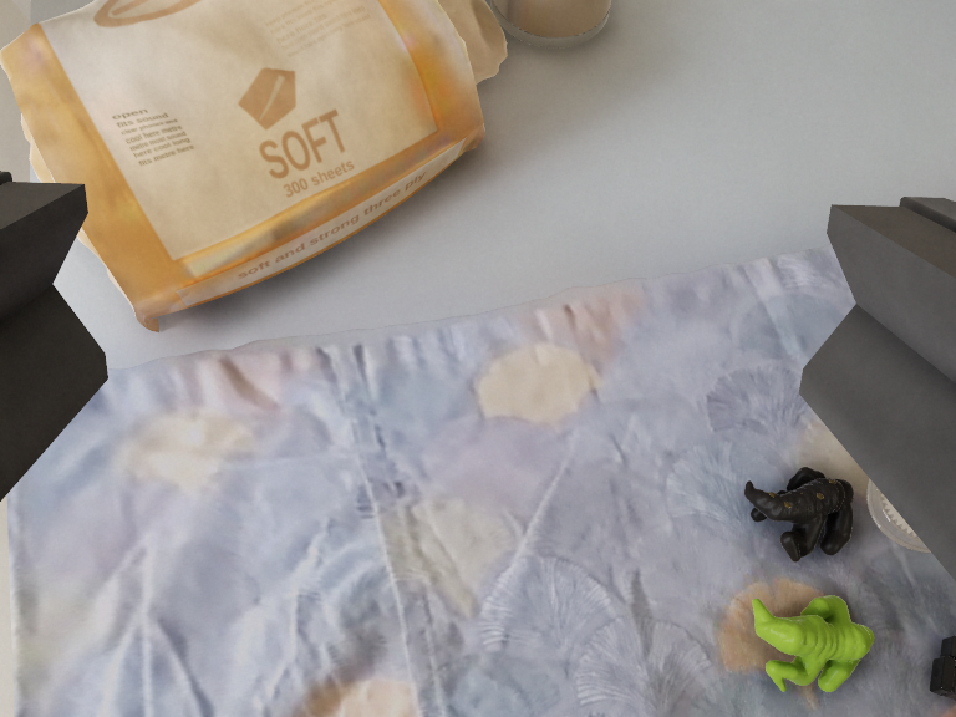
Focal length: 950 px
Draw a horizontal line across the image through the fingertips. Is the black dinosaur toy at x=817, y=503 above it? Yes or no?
No
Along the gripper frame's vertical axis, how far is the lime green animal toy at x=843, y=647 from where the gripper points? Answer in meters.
0.218 down
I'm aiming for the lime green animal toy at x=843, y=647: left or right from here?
right
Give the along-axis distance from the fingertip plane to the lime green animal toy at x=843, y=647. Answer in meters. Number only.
0.201
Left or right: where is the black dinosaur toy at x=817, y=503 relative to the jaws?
right
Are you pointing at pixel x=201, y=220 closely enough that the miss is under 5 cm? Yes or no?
No
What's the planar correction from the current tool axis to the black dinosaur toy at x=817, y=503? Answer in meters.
0.152 to the right and 0.176 down
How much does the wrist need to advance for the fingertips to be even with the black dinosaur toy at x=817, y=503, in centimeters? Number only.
24.3
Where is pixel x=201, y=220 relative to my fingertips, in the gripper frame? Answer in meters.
0.117 to the left, 0.071 down and 0.319 forward
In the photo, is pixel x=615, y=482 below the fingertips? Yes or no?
Yes
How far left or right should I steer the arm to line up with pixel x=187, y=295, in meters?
0.127 to the left
